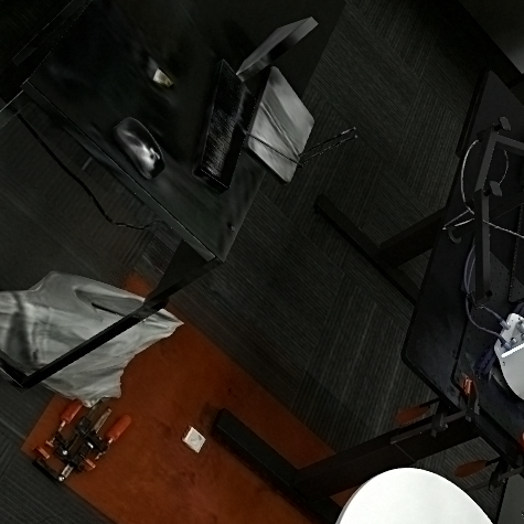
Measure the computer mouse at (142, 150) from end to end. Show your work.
Real size ≈ 11.4 cm
Edge pixels: (120, 122), (160, 172)
Size in the image = √((160 - 120)² + (172 - 122)²) = 64 px
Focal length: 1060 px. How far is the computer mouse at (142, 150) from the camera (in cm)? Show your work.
Distance from the camera = focal length × real size / size in the image = 1060 × 11.4 / 64 = 188.8 cm
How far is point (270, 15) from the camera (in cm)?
242.2
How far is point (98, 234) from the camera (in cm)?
276.7
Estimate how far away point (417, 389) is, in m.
3.470
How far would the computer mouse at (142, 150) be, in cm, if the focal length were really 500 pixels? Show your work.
Distance from the camera = focal length × real size / size in the image = 500 × 11.4 / 64 = 89.1 cm
